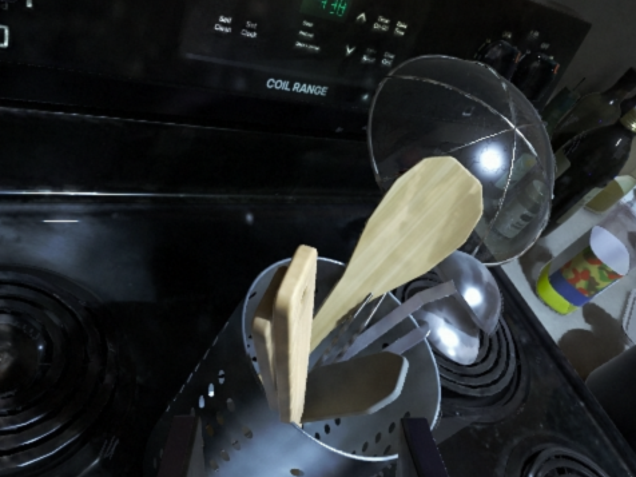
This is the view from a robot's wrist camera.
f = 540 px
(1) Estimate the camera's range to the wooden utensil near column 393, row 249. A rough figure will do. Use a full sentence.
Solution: From the viewpoint of this photo, the wooden utensil near column 393, row 249 is 32 centimeters away.
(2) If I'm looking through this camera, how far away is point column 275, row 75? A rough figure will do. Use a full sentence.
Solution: From the lens, point column 275, row 75 is about 45 centimeters away.
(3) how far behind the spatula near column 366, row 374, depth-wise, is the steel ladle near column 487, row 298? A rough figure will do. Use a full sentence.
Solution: Along the optical axis, the steel ladle near column 487, row 298 is offset behind the spatula near column 366, row 374 by 6 centimeters.
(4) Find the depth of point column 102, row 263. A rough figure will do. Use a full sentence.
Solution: Relative to the camera, point column 102, row 263 sits at a depth of 46 centimeters.
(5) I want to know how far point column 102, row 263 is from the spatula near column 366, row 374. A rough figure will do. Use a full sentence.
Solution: As the crow flies, point column 102, row 263 to the spatula near column 366, row 374 is 29 centimeters.
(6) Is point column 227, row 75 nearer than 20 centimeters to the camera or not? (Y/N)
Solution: N
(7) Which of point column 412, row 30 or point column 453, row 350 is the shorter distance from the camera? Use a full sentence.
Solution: Between point column 453, row 350 and point column 412, row 30, the nearer to the camera turns out to be point column 453, row 350.
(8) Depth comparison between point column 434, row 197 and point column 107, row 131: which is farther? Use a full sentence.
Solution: When point column 434, row 197 and point column 107, row 131 are compared by camera distance, the farther is point column 107, row 131.
